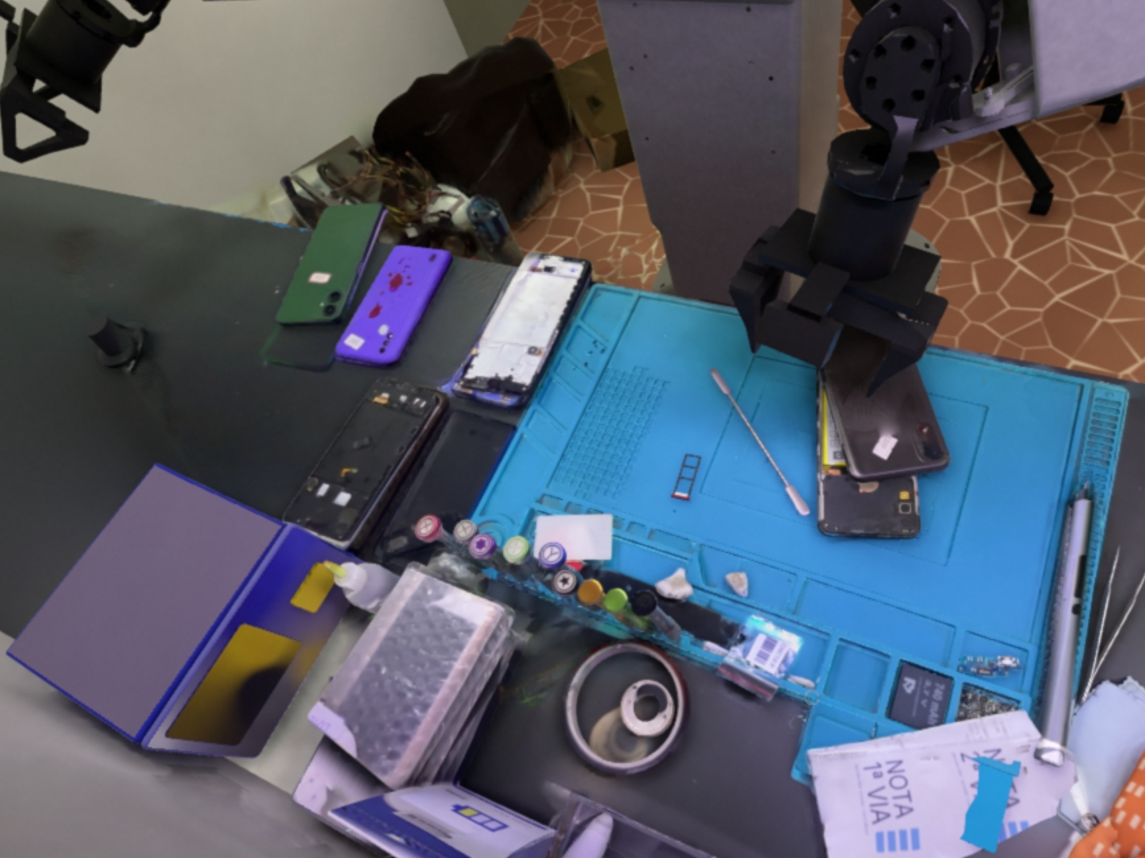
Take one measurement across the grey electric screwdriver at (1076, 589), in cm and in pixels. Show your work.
Actual size ≈ 19.8 cm
Edge pixels: (1047, 764), (1094, 482)
Size in the image = √((1094 - 1047)² + (764 - 482)²) = 286 px
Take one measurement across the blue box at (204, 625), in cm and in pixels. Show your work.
Actual size ≈ 18.6 cm
Edge pixels: (84, 553), (302, 683)
Size in the image = √((302 - 84)² + (683 - 553)²) = 254 px
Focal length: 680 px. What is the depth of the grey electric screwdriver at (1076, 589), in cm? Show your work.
Distance from the camera = focal length · actual size / size in the image = 680 · 19.8 / 286 = 47.1 cm
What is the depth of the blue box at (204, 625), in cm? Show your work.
Distance from the camera = focal length · actual size / size in the image = 680 · 18.6 / 254 = 49.8 cm
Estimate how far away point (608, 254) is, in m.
1.78
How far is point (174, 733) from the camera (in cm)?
44.3
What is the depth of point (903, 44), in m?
0.32
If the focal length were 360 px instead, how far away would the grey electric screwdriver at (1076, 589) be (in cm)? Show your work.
Distance from the camera = focal length · actual size / size in the image = 360 · 19.8 / 286 = 24.9 cm
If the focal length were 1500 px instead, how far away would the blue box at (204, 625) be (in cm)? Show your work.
Distance from the camera = focal length · actual size / size in the image = 1500 · 18.6 / 254 = 109.8 cm
